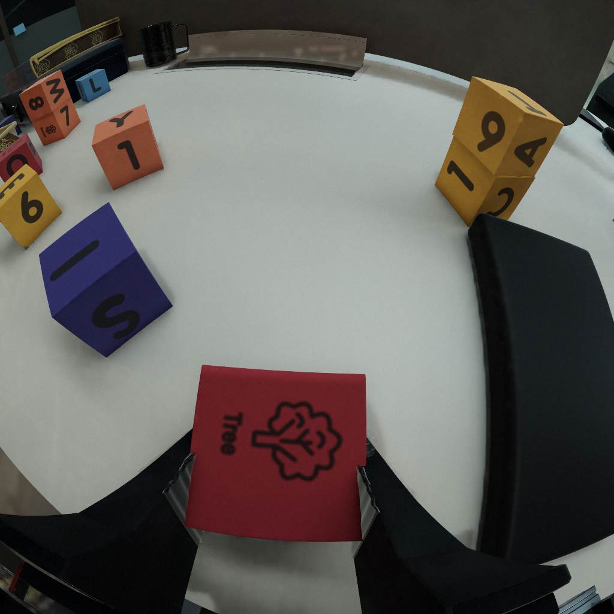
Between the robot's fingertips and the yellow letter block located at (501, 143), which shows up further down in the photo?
The robot's fingertips
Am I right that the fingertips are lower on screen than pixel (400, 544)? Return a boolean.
False
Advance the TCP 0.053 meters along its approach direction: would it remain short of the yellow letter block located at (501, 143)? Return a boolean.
True
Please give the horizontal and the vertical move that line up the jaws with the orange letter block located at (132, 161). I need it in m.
left 0.136, up 0.109
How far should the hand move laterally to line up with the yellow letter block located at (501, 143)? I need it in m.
right 0.125
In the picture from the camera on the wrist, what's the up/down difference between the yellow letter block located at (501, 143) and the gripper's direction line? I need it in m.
up 0.115
